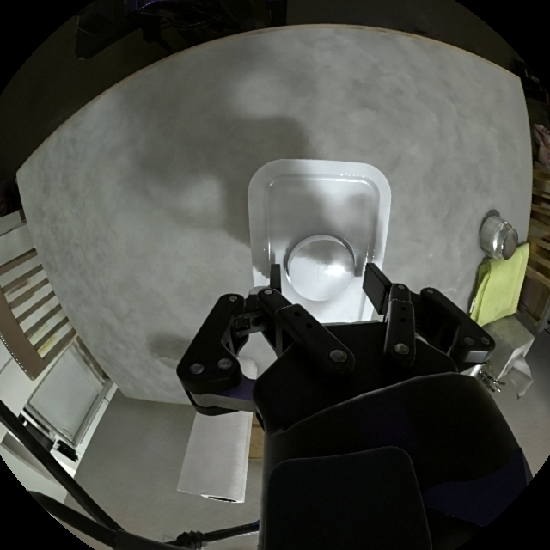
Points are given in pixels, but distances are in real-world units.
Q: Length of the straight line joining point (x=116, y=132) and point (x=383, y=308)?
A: 424 mm
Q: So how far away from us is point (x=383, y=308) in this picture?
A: 131 mm
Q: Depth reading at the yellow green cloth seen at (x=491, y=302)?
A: 348 mm
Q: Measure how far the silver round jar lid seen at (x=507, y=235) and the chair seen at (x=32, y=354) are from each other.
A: 1377 mm
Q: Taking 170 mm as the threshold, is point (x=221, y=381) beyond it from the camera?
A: No
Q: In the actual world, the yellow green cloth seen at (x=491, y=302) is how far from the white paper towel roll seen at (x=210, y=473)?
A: 641 mm
